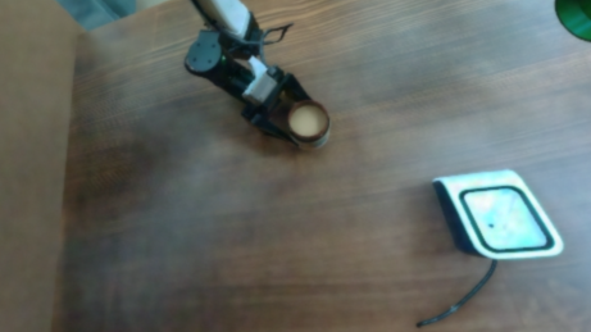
The distance between the camera and the white barcode scanner located at [505, 228] comes out to 44.1cm.
The distance between the camera and point [446, 69] comes out to 54.2cm.
The distance between the camera and point [100, 50] comes out to 62.3cm.
